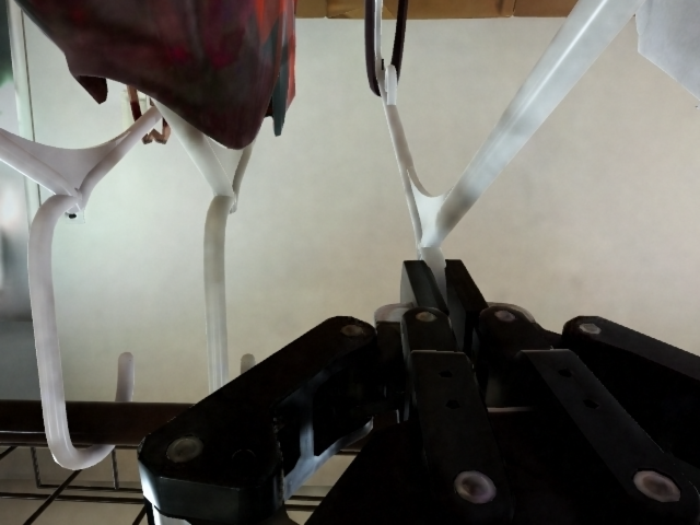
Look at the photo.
Relative to the camera, point <329, 1> sits at a depth of 1.65 meters.
In camera coordinates, point <260, 357> has a depth of 2.01 meters.
Of point <435, 142> and point <74, 183>, the one with the larger depth is point <435, 142>.
The camera sees point <413, 131> at a depth of 1.85 meters.
Point <378, 220> sits 1.91 meters from the camera.
Point <448, 114> is at a depth of 1.84 meters.
